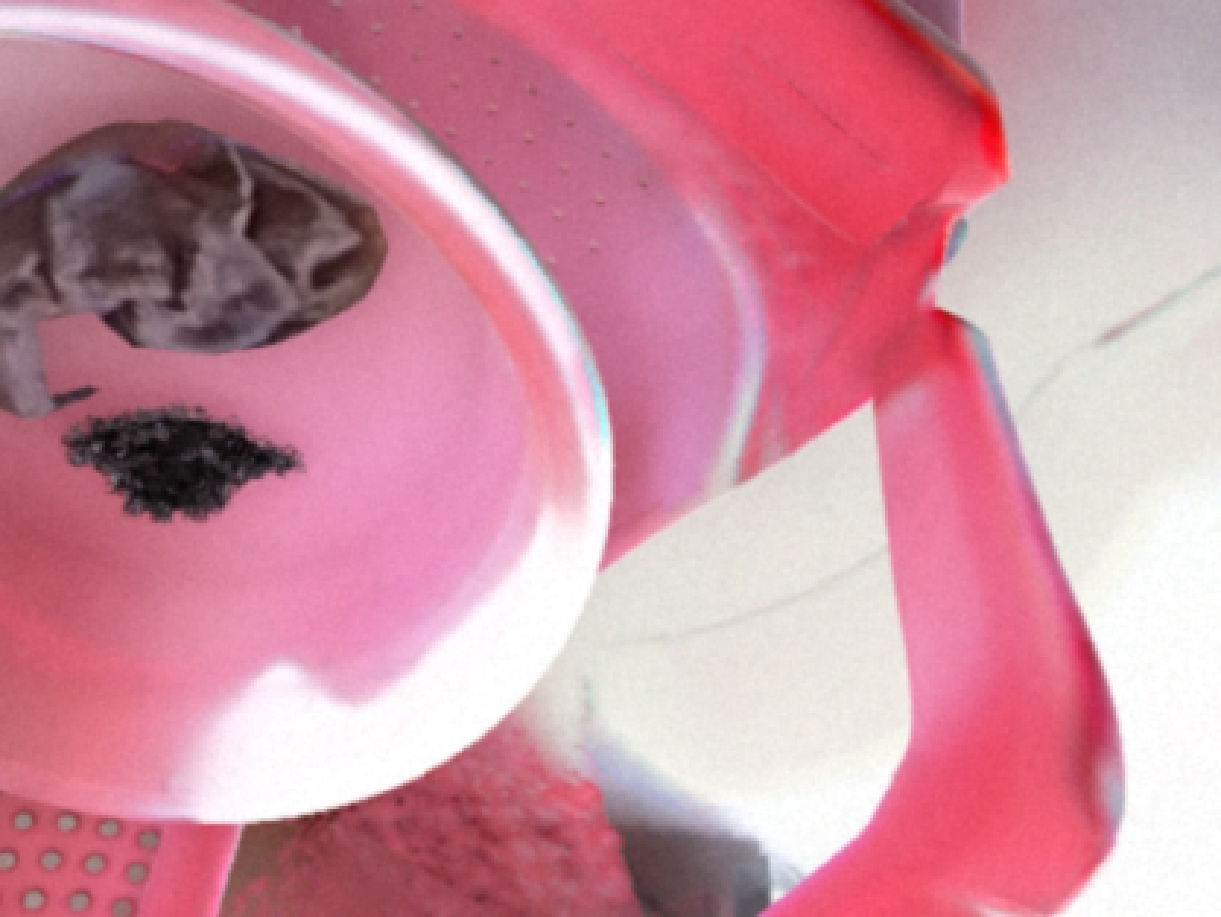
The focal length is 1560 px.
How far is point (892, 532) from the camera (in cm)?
48.4
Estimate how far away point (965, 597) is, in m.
0.447
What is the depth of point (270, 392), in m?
0.591
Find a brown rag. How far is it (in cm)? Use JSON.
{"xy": [191, 240], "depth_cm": 52.0}
